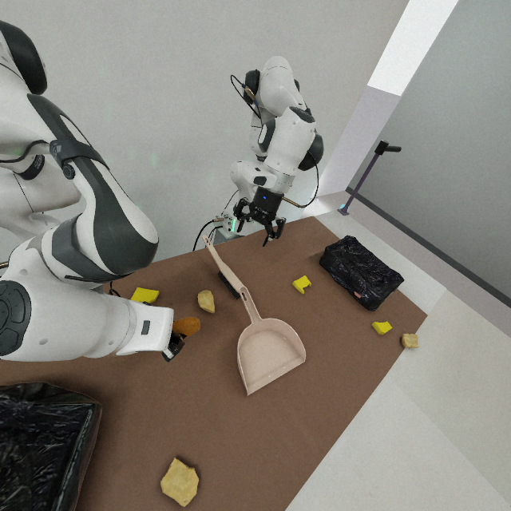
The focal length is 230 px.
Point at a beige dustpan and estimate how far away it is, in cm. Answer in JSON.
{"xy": [257, 342], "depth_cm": 74.4}
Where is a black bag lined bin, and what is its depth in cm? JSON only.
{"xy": [364, 286], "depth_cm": 96.4}
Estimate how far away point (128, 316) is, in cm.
32.7
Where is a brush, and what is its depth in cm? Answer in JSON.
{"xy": [234, 282], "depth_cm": 82.4}
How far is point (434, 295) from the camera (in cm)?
119.4
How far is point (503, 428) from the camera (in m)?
0.77
